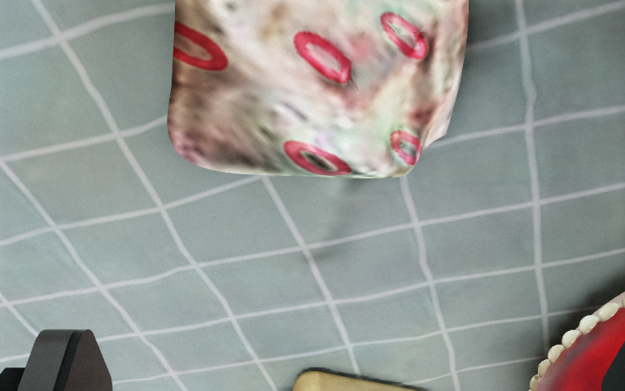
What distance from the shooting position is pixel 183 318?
311 millimetres

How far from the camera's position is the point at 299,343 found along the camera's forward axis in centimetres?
32.5

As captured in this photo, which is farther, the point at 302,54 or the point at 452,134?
the point at 452,134

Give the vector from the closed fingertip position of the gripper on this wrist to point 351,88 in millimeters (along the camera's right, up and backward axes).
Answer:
(3, 52, -65)

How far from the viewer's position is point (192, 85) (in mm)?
181

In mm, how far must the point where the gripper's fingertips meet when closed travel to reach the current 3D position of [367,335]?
214

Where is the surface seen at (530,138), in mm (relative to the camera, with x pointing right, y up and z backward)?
(79, 21, -236)

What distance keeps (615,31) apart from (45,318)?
0.270m

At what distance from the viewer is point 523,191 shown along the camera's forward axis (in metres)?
0.253

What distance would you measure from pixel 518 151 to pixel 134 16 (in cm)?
14.2

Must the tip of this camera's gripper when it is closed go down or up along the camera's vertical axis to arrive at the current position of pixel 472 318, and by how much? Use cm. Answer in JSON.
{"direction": "down", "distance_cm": 3.6}

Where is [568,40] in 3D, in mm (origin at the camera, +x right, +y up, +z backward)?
(82, 50, -208)

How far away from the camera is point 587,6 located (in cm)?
20.1

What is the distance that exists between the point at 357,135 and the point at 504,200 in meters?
0.095

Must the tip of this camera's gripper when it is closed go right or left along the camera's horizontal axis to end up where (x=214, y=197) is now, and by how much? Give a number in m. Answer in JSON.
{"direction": "left", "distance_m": 0.046}

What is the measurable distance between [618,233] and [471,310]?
0.074m

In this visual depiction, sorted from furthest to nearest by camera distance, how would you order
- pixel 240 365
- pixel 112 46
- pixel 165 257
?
pixel 240 365, pixel 165 257, pixel 112 46

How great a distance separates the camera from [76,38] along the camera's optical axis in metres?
0.208

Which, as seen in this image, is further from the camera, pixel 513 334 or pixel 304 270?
pixel 513 334

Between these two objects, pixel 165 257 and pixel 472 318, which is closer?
pixel 165 257

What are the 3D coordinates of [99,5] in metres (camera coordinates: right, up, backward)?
(-0.066, 0.059, -0.200)

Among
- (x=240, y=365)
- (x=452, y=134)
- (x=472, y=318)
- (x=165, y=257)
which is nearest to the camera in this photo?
(x=452, y=134)

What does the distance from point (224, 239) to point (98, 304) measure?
0.253ft

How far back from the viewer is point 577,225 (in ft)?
0.870

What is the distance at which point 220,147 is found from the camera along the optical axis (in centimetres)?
19.9

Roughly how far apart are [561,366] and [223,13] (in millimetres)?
219

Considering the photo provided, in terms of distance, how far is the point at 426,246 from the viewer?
27.5 centimetres
